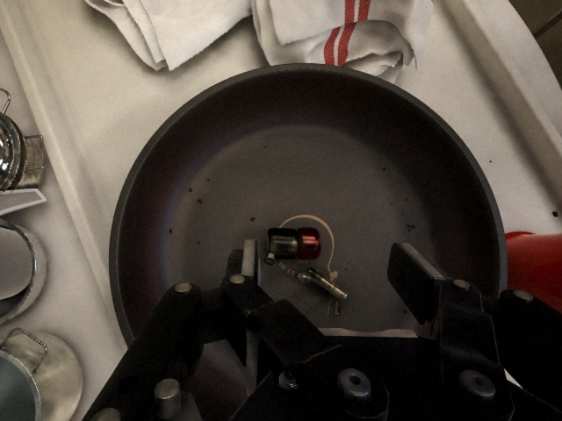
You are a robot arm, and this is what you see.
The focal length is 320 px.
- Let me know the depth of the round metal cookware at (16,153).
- Approximately 26.2 centimetres
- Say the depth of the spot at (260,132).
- Approximately 31.4 centimetres
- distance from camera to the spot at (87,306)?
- Approximately 28.7 centimetres
